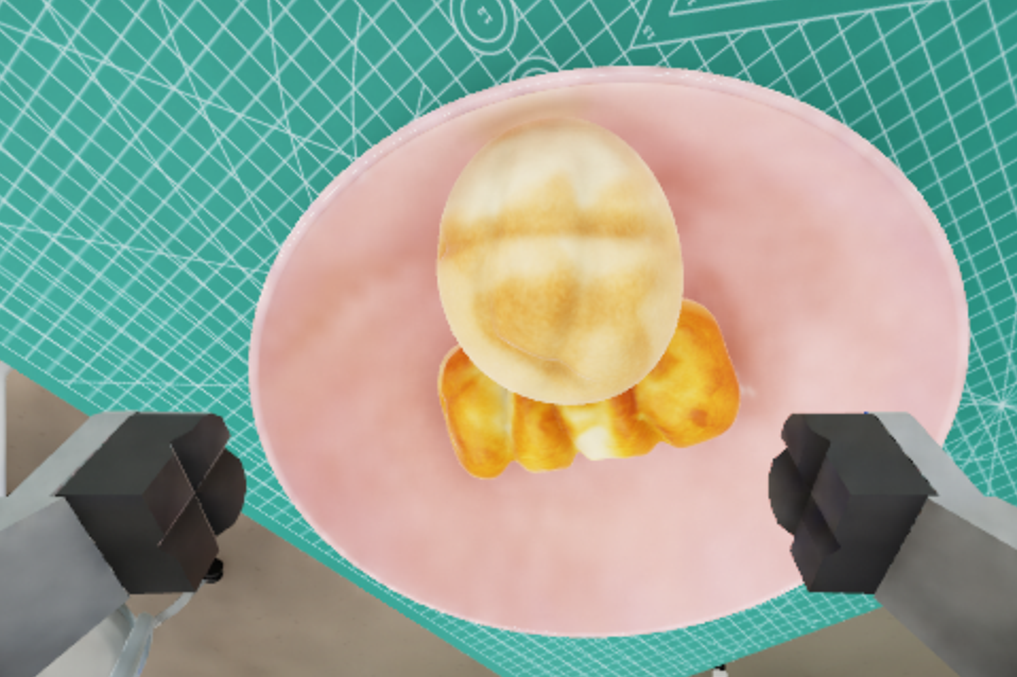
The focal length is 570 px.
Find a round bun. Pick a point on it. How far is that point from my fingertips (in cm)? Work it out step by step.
Where the fingertips would meet: pixel (506, 442), depth ≈ 8.3 cm
Round bun: pixel (548, 298), depth ≈ 14.4 cm
Forward = object depth - fingertip depth = 14.4 - 8.3 = 6.1 cm
Right of the fingertips ≈ 0.7 cm
Down from the fingertips ≈ -2.9 cm
Total distance = √(forward² + right² + down²) = √(6.1² + 0.7² + (-2.9)²) = 6.8 cm
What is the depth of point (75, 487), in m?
0.063
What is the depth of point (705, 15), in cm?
18.8
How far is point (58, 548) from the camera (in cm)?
6.3
